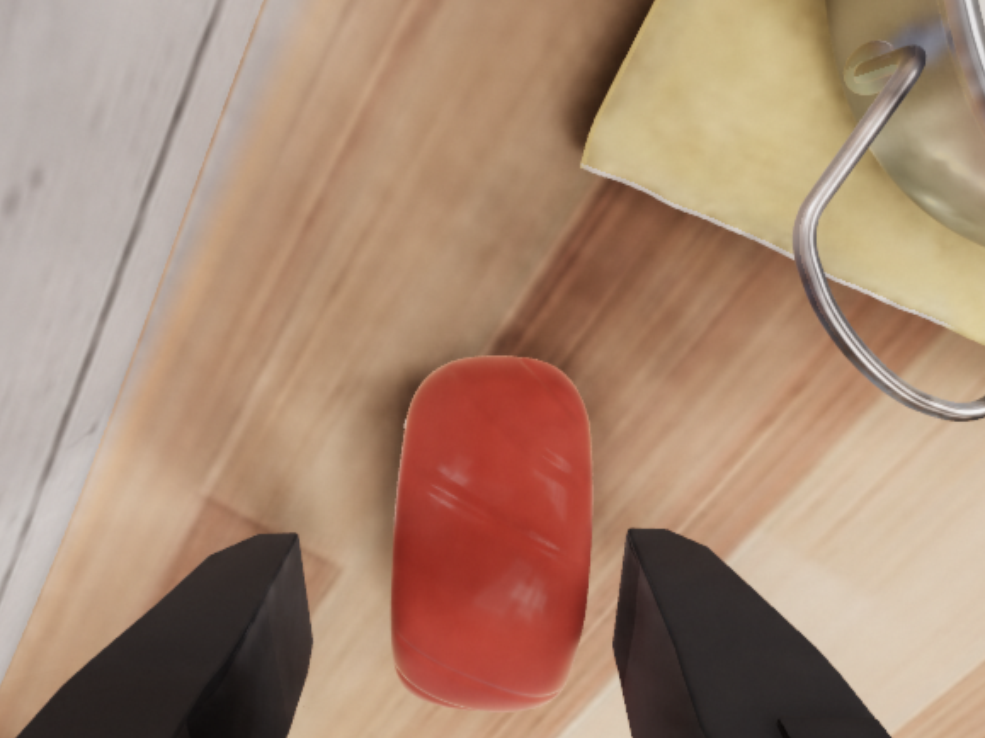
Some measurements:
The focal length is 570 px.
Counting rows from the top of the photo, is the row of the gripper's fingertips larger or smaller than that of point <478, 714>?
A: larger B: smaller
B: smaller
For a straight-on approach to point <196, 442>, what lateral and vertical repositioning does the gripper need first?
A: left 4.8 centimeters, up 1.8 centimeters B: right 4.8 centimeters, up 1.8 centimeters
A: left 4.8 centimeters, up 1.8 centimeters
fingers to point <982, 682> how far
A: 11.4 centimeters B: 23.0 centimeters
A: 11.4 centimeters
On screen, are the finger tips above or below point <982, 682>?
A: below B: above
B: above
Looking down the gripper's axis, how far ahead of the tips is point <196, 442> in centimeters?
1.7 centimeters
